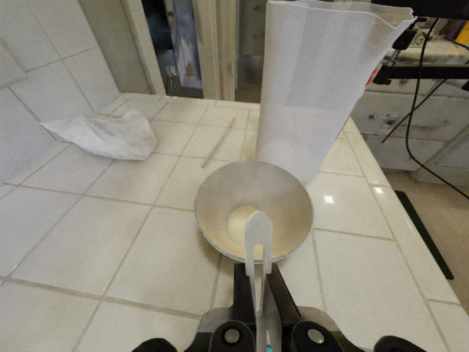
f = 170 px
The gripper's remaining advance to be level with the translucent pitcher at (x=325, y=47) is 6 cm.
The picture puts the crumpled white paper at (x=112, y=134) at a depth of 30 cm.
Using the gripper's own axes, the move from the fingertips to the wooden skewer is 6 cm left, 7 cm up and 22 cm forward.
In the tool frame, the up-or-down offset from the tool line to the translucent pitcher is 16 cm up.
To center on the crumpled white paper, the arm must translate left.
In image space, the end effector points at the crumpled white paper after moving up.
